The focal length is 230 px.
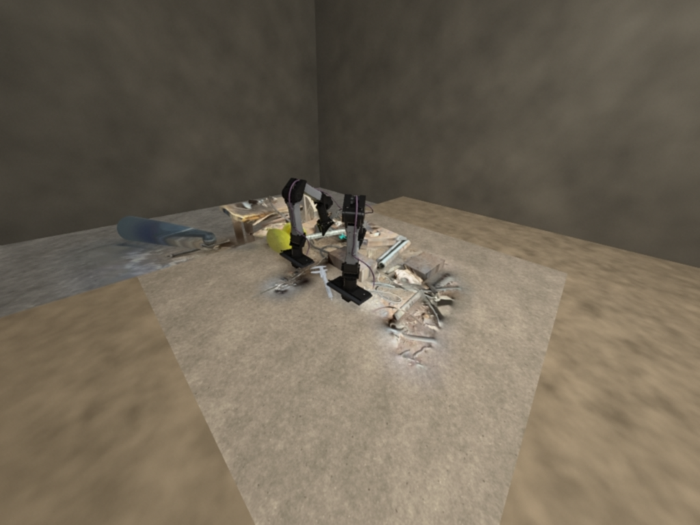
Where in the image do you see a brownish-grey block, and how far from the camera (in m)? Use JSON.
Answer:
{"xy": [420, 266], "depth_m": 1.394}

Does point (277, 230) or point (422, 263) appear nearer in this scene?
point (422, 263)

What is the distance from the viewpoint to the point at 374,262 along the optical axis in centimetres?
138.5

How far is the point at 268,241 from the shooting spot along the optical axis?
155.2 cm

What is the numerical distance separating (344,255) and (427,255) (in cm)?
54.5

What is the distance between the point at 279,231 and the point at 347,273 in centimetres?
66.6

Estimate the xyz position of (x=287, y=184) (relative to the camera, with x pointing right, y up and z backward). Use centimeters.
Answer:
(-33.0, 41.3, -124.0)

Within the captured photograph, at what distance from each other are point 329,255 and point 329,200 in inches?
14.31

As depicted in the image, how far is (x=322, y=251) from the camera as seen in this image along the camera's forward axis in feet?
5.215

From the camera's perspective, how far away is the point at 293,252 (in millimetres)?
1384

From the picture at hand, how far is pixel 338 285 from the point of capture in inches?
46.17

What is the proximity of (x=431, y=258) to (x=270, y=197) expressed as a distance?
4.381 feet

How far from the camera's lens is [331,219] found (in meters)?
1.544

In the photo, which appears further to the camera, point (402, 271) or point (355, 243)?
point (402, 271)

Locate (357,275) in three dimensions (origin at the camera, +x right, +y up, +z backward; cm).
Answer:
(3.5, -6.1, -112.9)

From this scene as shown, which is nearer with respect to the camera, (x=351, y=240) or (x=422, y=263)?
(x=351, y=240)

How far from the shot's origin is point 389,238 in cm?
169.9

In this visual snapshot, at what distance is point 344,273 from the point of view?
1.141 meters
